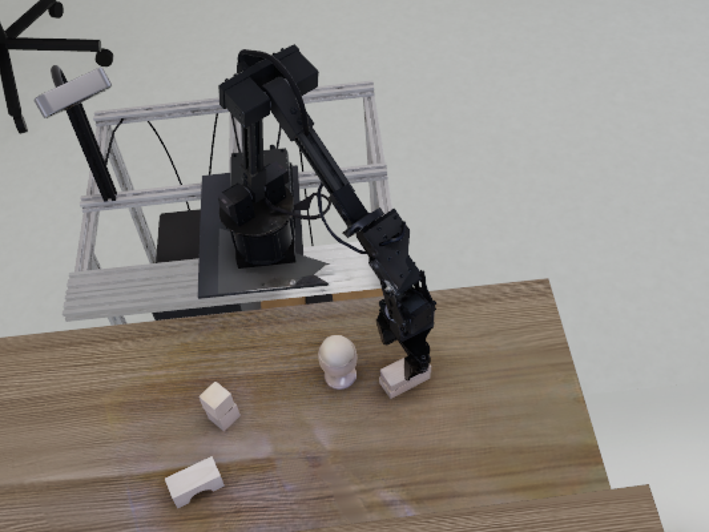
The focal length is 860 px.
<question>Depth estimate for the wooden egg cup at (345, 371), please. Measure in cm. No need to be exact.</question>
<answer>109</answer>
<question>the depth at the white block at (214, 399)? Measure in cm. No need to be exact.</question>
<answer>106</answer>
<question>From where this photo was taken, how far away is the spot at pixel (458, 471)? Measure in cm. No need to be exact.</question>
<answer>104</answer>
<question>i need the depth for the wooden arch block at (178, 488)
Measure in cm. No need to be exact.</question>
<answer>102</answer>
<question>Quick one: depth of the spot at pixel (97, 410)? Measure in cm. No need to be exact.</question>
<answer>113</answer>
<question>Please report the distance between the lens and the spot at pixel (450, 451). Measure in cm. No need to be exact.</question>
<answer>106</answer>
<question>camera to the spot at pixel (56, 518) distance pls
Measure in cm. No need to be exact.</question>
<answer>104</answer>
<question>Estimate the camera's range to the spot at pixel (455, 330). Measure in cm. No need to be exact.</question>
<answer>117</answer>
